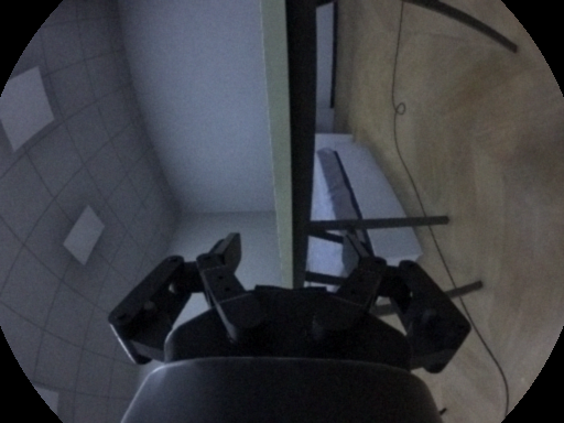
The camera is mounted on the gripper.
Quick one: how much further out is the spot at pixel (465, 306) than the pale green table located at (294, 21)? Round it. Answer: approx. 48 centimetres
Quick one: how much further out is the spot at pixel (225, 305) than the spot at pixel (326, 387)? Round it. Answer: approx. 4 centimetres
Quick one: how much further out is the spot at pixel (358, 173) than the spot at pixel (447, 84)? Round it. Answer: approx. 85 centimetres
